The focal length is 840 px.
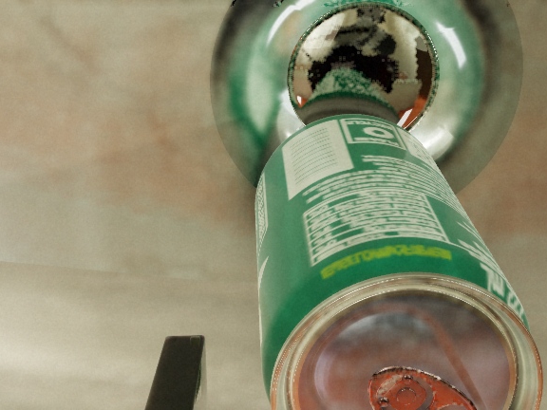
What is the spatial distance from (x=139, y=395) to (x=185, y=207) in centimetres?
6.2

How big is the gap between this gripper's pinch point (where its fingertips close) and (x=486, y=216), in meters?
0.106

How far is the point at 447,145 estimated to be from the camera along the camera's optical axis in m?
0.259

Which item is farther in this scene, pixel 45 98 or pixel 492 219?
pixel 492 219

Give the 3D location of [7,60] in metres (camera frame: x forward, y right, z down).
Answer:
(0.240, -0.076, -0.041)

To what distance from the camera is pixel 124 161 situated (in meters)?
0.254

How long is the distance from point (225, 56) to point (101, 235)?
6.9 centimetres

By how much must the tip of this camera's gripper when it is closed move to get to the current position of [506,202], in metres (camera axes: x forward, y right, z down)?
(0.094, 0.044, -0.030)

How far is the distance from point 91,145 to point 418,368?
5.10 inches

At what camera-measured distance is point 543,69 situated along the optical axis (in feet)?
0.814

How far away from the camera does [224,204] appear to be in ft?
0.855

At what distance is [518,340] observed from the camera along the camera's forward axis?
164 mm

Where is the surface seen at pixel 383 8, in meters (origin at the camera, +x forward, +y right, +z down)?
(0.247, 0.032, -0.058)

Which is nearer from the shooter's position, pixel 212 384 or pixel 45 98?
pixel 45 98

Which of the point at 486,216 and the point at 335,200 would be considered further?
the point at 486,216

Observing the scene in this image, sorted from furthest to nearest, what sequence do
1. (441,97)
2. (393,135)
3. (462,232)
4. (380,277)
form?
(441,97), (393,135), (462,232), (380,277)

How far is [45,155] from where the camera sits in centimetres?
25.1

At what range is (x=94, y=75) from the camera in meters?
0.243

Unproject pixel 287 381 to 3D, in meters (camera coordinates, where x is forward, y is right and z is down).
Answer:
(0.169, 0.003, 0.035)

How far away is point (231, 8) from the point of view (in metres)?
0.238

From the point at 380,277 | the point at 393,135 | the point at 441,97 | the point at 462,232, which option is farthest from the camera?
the point at 441,97

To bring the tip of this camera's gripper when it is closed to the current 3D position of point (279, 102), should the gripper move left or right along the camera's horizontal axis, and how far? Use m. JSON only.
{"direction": "left", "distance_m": 0.027}

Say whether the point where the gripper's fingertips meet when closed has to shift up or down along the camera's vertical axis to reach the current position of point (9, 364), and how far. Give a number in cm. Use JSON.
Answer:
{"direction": "down", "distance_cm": 2.1}

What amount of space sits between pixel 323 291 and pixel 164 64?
10.7 centimetres

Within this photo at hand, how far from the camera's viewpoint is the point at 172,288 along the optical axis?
0.270 meters

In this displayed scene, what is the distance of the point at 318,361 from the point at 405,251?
0.027 metres

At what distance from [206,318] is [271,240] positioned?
7.9 cm
